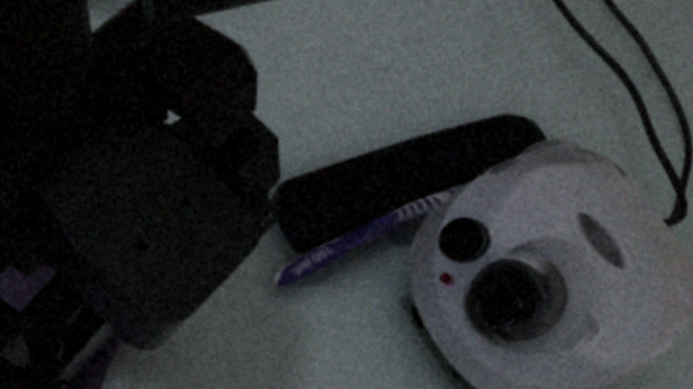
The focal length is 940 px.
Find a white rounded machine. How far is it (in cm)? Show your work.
Location: (608, 279)
Opposite edges: (436, 361), (654, 210)
Size in pixels = √((654 − 436)² + (361 − 210)²) = 265 px
Physical size ≈ 13.9 cm
Distance = focal length × physical size ÷ size in pixels = 940 × 13.9 ÷ 265 = 49.3 cm
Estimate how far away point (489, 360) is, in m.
0.462
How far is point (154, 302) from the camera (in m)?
0.264
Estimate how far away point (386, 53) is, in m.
0.615
